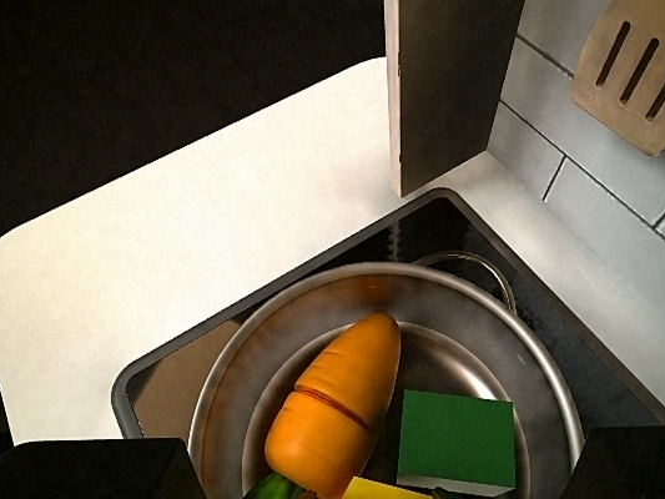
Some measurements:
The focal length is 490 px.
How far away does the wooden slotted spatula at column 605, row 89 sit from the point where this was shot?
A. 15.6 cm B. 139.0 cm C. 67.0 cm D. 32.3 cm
A. 15.6 cm

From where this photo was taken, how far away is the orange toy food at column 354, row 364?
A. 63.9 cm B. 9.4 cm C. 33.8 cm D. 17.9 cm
D. 17.9 cm

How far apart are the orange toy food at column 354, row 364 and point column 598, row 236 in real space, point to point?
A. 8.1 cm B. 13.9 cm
B. 13.9 cm

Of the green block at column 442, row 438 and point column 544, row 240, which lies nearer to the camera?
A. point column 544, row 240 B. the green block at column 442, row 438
B. the green block at column 442, row 438

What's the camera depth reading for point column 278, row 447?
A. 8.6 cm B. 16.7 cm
B. 16.7 cm

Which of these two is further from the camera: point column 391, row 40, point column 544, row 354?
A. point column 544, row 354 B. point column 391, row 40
B. point column 391, row 40

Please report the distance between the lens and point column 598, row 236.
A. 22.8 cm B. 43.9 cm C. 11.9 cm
A. 22.8 cm

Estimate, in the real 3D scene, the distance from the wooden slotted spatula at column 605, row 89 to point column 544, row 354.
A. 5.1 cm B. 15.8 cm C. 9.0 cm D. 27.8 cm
C. 9.0 cm

